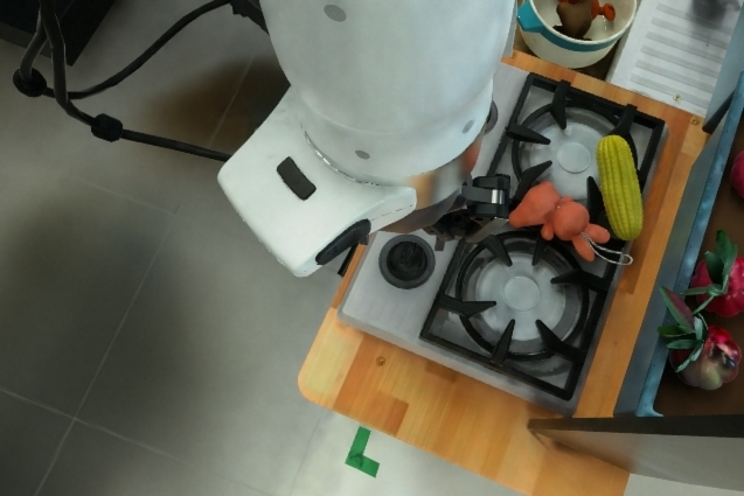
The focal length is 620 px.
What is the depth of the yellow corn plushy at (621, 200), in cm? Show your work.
Actual size ≈ 9.2 cm
Endpoints: (610, 135), (629, 240)
Apparent size = √((629 - 610)² + (240 - 135)²) = 107 px
Depth = focal length · actual size / apparent size = 620 · 9.2 / 107 = 53.3 cm
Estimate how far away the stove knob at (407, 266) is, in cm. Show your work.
Actual size ≈ 3.6 cm
Endpoints: (407, 240), (407, 281)
Apparent size = 281 - 240 = 41 px
Depth = focal length · actual size / apparent size = 620 · 3.6 / 41 = 54.4 cm
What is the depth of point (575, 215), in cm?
52.4
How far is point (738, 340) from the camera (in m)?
0.42
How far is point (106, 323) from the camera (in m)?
1.13
